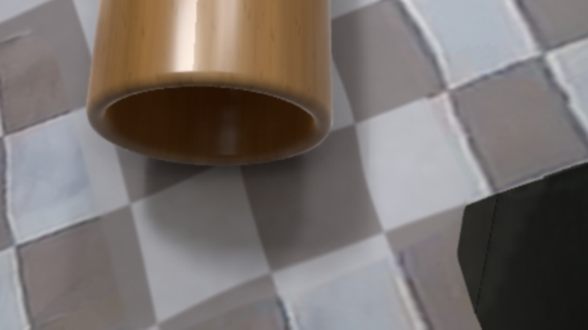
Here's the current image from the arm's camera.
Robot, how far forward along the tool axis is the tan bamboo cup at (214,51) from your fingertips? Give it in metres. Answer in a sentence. Ignoring sideways offset, the tan bamboo cup at (214,51) is ahead of the fingertips along the gripper's pointing direction by 0.06 m.
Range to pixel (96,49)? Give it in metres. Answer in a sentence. From the lens, pixel (96,49) is about 0.20 m away.
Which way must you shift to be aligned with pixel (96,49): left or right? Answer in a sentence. Relative to the end effector, pixel (96,49) falls on the left.
